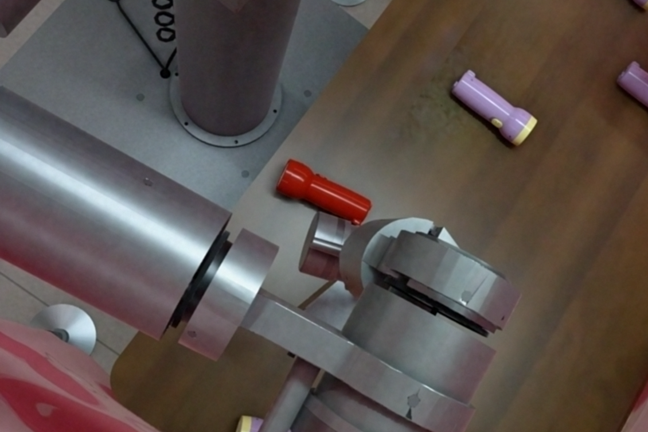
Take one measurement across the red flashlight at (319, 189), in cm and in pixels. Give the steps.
Real size ≈ 11.9 cm
Opposite edges: (282, 173), (368, 212)
Apparent size = √((368 − 282)² + (212 − 173)²) = 94 px
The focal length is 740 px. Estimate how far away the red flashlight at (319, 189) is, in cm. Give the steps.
Distance from the camera = focal length × real size ÷ apparent size = 740 × 11.9 ÷ 94 = 93.7 cm
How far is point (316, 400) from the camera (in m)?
0.332
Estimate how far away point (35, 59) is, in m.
1.228
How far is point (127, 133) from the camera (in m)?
1.242
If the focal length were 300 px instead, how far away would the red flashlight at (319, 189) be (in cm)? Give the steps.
Distance from the camera = focal length × real size ÷ apparent size = 300 × 11.9 ÷ 94 = 38.0 cm
